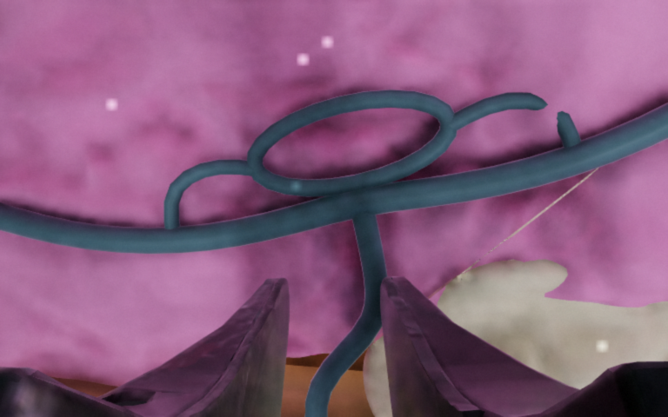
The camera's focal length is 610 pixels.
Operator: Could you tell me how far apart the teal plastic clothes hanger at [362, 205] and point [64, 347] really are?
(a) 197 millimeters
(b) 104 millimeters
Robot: b
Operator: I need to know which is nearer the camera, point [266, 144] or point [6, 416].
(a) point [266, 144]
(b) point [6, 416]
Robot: b
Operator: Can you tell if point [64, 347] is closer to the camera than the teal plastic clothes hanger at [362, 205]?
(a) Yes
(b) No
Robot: b
